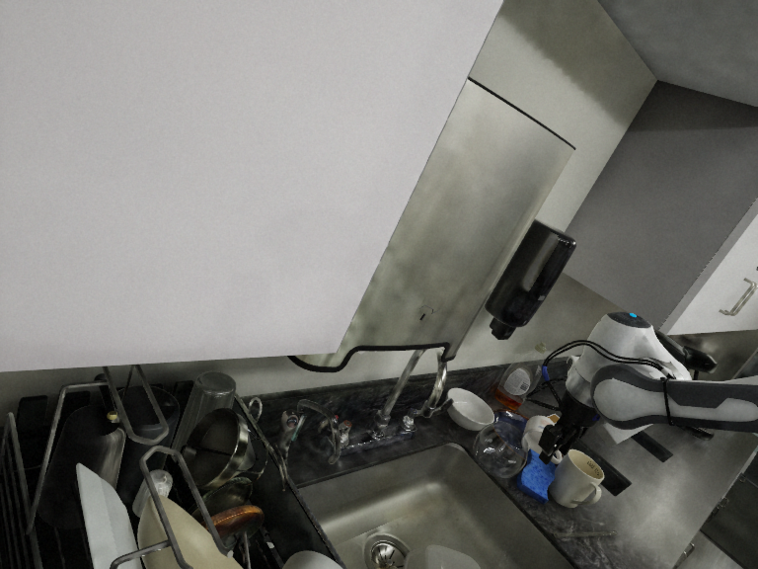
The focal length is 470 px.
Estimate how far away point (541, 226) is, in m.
1.04
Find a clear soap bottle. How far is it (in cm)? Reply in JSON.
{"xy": [531, 368], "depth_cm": 139.3}
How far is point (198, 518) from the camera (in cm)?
58.0
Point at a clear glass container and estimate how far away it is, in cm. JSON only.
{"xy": [498, 445], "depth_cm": 107.1}
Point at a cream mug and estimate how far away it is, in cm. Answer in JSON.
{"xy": [576, 482], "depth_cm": 108.3}
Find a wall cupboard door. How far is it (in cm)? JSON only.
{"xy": [728, 274], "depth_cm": 110.5}
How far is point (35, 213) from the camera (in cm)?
19.9
